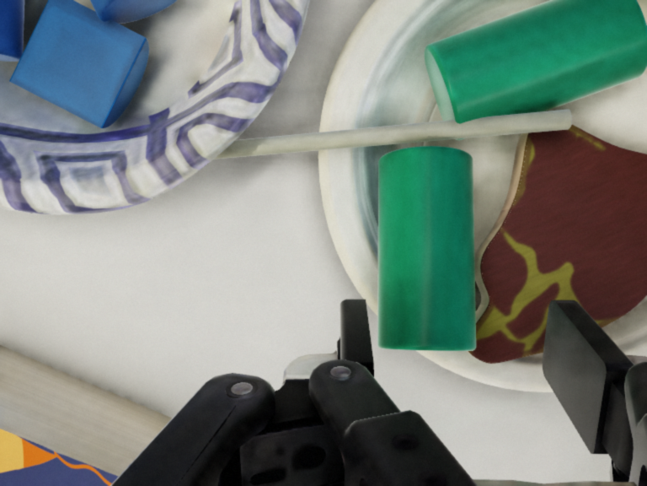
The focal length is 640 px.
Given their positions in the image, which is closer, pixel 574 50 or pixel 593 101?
pixel 574 50

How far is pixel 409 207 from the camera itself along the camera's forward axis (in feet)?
0.615

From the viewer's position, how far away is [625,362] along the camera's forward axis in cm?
13.0

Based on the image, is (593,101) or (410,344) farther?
(593,101)

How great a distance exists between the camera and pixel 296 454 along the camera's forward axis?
0.117 metres

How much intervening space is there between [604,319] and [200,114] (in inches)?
5.54

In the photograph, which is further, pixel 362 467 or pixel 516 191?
pixel 516 191

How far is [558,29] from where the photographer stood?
0.184 m

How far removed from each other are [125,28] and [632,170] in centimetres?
16.6

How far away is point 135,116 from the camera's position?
21.0cm

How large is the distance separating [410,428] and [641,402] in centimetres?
4.5

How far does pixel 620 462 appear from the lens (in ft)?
0.414

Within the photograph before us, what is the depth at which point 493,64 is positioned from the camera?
0.606 ft

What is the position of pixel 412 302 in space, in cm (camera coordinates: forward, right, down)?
(18.3, 2.6, 1.7)

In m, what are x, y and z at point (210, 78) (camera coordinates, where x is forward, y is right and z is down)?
(0.202, -0.036, -0.052)

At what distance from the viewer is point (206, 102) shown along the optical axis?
185 millimetres

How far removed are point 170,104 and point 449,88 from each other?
0.090 metres
